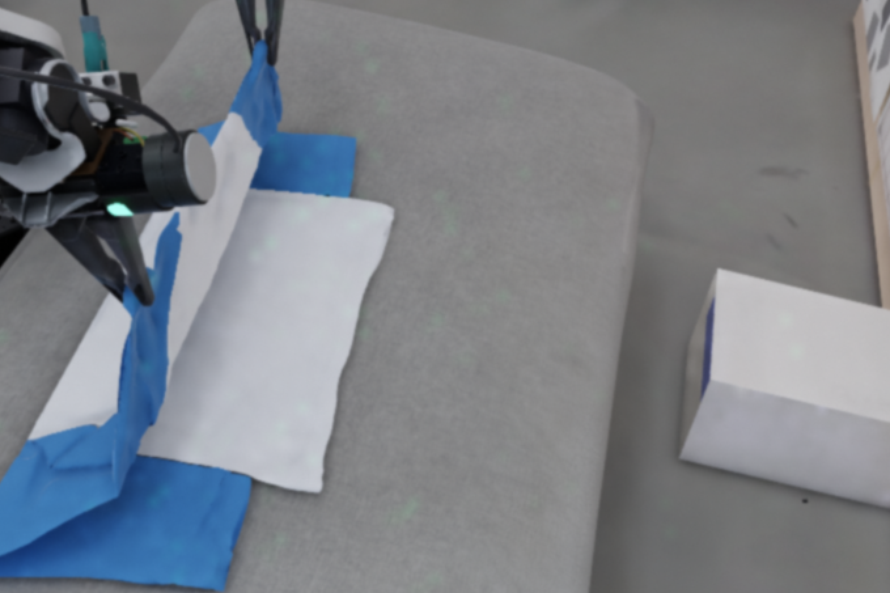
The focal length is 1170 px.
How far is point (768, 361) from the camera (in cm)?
138.7
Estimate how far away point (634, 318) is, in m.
1.61
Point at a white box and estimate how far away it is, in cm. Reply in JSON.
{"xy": [795, 416], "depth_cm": 136.7}
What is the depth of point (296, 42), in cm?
130.1
